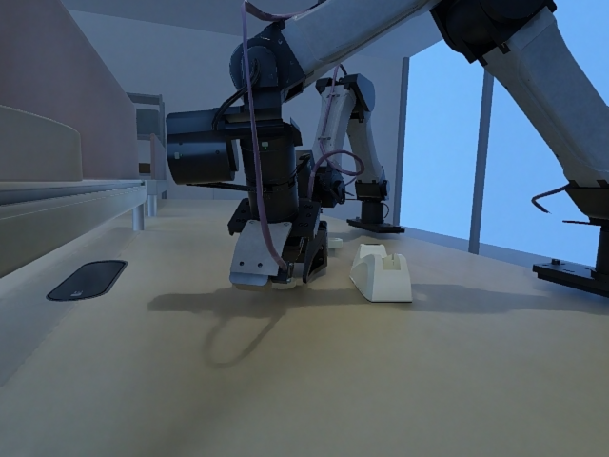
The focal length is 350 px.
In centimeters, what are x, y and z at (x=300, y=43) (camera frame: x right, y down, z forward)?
(-0.4, -17.7, 33.6)

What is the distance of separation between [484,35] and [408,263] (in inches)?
15.06

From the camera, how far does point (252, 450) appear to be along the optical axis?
0.608 ft

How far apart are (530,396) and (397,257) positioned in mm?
217

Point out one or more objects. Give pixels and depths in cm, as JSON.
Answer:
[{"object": "black cable grommet cover", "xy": [97, 280], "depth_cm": 48.0}, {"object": "white tape dispenser", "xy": [372, 277], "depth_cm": 42.5}]

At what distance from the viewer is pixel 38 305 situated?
38.5 centimetres

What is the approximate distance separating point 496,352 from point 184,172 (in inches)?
13.08

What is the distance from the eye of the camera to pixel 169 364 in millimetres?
270

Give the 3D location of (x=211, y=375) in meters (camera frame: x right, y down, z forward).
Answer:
(-0.067, 0.107, 0.256)

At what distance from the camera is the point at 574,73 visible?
1.188 ft

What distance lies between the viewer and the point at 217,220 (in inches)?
49.51

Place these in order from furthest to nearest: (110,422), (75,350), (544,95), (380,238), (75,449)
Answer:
(380,238) → (544,95) → (75,350) → (110,422) → (75,449)

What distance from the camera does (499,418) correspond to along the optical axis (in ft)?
0.711

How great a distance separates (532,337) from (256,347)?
261 mm

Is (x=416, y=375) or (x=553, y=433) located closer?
(x=553, y=433)

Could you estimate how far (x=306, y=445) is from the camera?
0.624ft

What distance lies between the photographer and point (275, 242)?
1.241ft

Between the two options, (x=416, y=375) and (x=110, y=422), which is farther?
(x=416, y=375)
